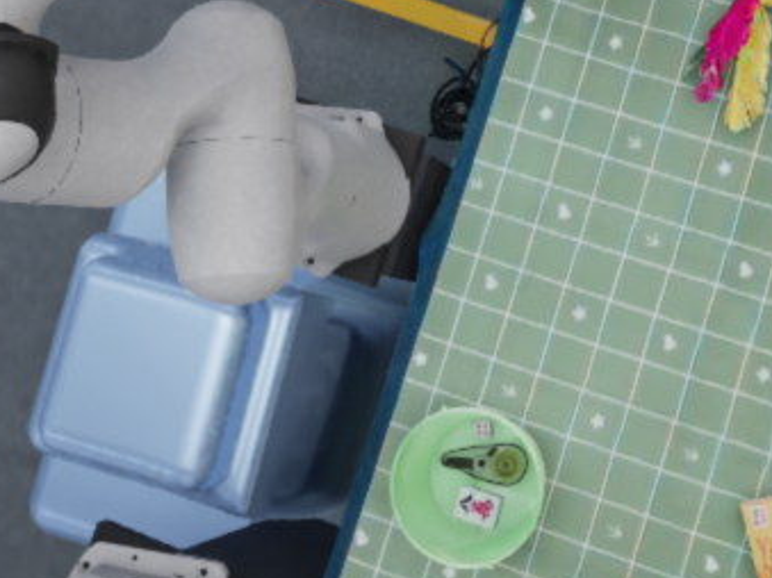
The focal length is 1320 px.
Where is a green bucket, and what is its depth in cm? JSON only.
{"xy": [415, 499], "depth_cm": 131.8}
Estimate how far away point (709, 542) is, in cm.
131.3
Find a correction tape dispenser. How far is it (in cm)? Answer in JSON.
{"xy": [483, 458], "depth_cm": 135.2}
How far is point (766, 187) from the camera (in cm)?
136.4
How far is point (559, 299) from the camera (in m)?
1.384
